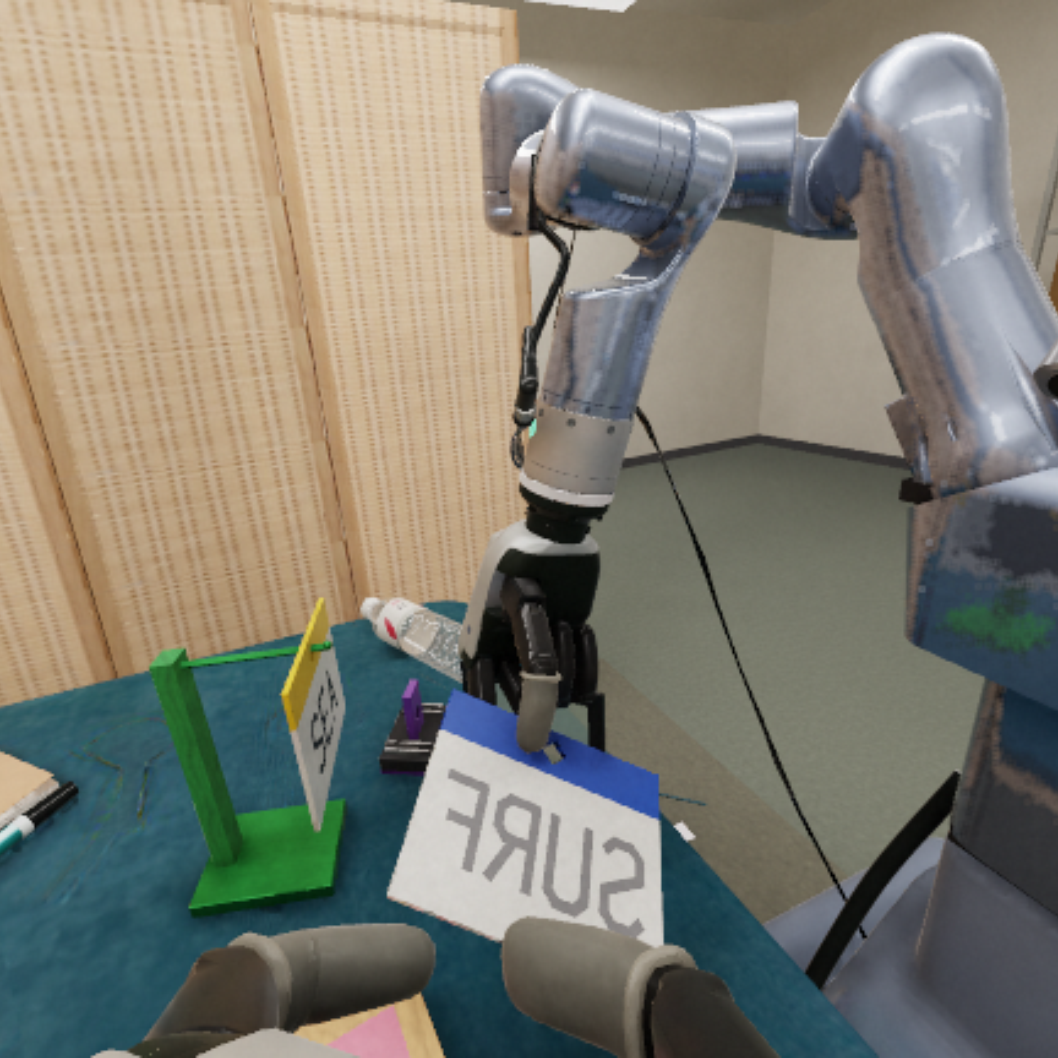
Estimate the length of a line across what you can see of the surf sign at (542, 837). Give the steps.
Physical size ≈ 13.2 cm
Endpoints: (418, 796), (661, 877)
Size in the image = √((661 − 418)² + (877 − 796)²) = 256 px
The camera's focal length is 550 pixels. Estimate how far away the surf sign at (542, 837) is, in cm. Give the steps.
Depth = focal length × physical size ÷ size in the image = 550 × 13.2 ÷ 256 = 28.4 cm
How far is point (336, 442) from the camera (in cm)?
116.1
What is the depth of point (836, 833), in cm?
125.3
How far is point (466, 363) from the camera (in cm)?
122.6
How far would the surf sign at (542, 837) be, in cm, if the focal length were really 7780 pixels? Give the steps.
Depth = focal length × physical size ÷ size in the image = 7780 × 13.2 ÷ 256 = 401.2 cm
